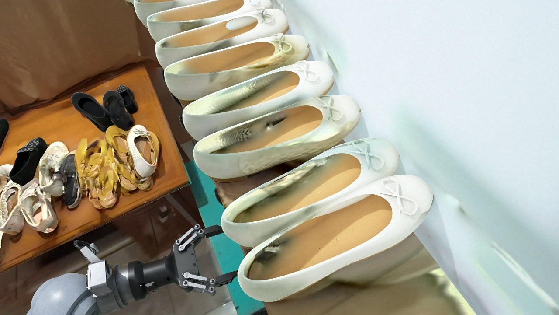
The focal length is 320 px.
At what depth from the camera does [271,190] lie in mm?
428

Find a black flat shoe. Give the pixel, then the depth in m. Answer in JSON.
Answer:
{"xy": [122, 123], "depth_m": 1.263}

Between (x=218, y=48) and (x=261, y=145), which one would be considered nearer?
(x=261, y=145)

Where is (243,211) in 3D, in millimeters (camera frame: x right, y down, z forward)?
(-48, 72, 424)

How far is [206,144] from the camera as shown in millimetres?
460

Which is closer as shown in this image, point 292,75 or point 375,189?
point 375,189

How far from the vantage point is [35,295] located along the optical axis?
51.4 cm

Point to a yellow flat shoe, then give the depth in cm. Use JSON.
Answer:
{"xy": [94, 158], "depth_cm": 120.0}

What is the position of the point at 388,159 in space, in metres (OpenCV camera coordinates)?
(0.140, 0.003, 0.416)

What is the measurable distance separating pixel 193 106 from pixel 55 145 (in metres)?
1.08

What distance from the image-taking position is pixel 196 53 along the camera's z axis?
1.812ft

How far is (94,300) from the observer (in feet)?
1.71

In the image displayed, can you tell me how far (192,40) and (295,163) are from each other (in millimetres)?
319

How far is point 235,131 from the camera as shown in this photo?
470 mm

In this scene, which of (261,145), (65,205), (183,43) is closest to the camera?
(261,145)

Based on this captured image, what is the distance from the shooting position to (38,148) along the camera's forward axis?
4.007ft

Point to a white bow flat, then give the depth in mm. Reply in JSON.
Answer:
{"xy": [134, 138], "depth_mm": 1193}

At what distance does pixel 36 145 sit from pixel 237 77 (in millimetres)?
1106

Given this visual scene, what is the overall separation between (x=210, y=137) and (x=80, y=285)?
33.4 centimetres

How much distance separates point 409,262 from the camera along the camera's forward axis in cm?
37.9
